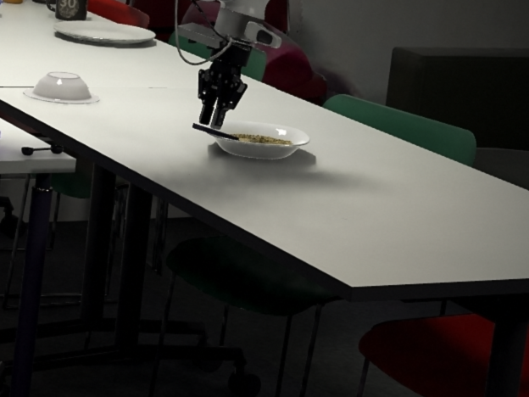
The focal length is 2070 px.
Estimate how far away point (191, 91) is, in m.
4.69
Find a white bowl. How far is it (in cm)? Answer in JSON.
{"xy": [47, 86], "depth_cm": 443.5}
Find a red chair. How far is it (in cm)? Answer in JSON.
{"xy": [416, 359], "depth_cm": 391.2}
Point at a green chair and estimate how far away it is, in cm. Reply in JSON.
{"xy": [270, 296], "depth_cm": 423.5}
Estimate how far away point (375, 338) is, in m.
4.00
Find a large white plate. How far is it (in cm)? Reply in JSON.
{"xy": [111, 36], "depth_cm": 528.8}
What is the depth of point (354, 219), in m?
3.63
